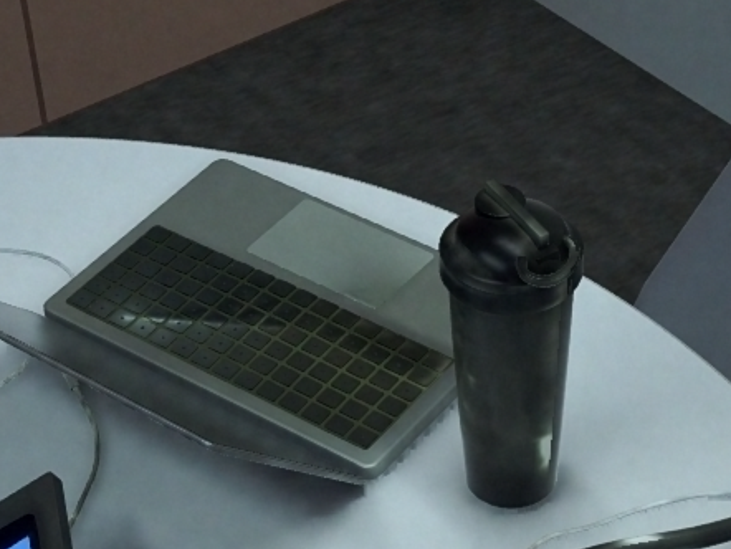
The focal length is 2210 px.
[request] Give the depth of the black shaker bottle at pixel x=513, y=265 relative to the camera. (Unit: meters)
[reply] 1.36 metres
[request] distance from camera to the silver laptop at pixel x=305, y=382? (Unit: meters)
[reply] 1.59 metres
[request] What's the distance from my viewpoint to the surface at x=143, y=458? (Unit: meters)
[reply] 1.57 metres
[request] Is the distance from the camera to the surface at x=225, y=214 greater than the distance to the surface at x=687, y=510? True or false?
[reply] true
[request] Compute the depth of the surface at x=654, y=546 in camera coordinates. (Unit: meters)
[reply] 1.42 metres
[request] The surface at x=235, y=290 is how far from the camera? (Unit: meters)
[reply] 1.67 metres
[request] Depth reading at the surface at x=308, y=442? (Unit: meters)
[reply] 1.55 metres
